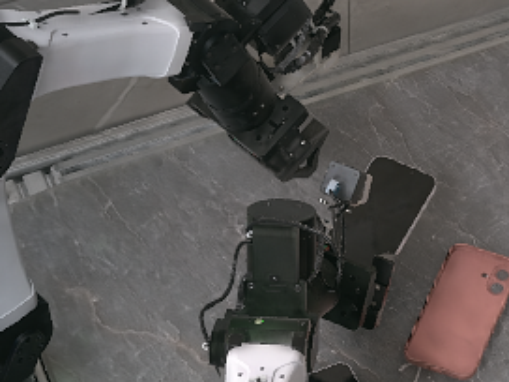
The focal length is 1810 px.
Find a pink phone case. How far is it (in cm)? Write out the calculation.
Pixel: (470, 298)
Endpoints: (426, 296), (495, 326)
Apparent size = sqrt((495 - 426)^2 + (326 - 296)^2) = 75 px
Actual size ≈ 7.7 cm
Depth = focal length * actual size / apparent size = 1810 * 7.7 / 75 = 185.8 cm
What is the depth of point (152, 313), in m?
1.796
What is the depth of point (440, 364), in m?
1.778
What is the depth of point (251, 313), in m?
1.558
